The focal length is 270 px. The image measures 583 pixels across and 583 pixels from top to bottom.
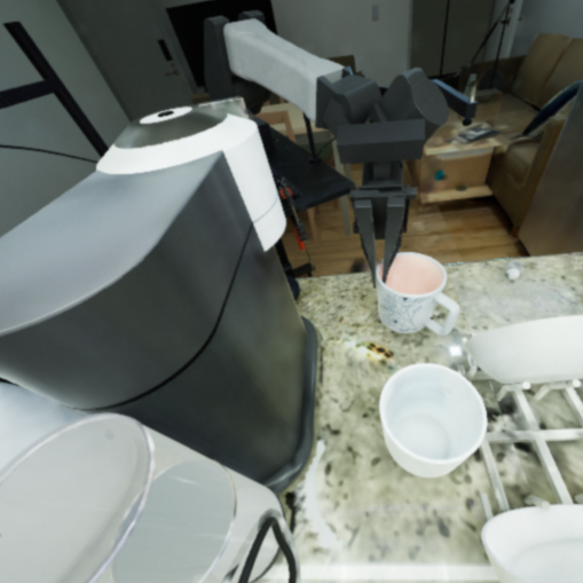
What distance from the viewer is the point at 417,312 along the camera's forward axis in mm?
348

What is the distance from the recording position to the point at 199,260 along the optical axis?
0.596 feet

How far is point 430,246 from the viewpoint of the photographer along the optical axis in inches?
73.25

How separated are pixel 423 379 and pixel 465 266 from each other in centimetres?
32.8

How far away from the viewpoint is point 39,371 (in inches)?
5.42

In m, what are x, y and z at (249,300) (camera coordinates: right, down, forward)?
(-0.029, 0.012, 0.240)

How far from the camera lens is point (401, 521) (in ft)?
0.766

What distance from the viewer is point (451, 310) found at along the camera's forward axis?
1.013 ft

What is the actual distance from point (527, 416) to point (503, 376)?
0.276 feet

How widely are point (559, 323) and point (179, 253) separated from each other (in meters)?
0.301

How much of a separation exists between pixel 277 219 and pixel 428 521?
1.166 ft

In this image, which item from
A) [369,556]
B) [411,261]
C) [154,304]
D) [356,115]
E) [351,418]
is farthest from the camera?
[411,261]

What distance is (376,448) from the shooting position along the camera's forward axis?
0.960ft

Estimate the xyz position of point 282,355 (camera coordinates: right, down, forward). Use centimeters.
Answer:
(-0.3, 7.6, 30.1)

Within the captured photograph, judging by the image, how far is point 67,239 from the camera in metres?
0.174

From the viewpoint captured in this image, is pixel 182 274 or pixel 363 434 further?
pixel 363 434

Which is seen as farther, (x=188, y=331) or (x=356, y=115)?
(x=356, y=115)
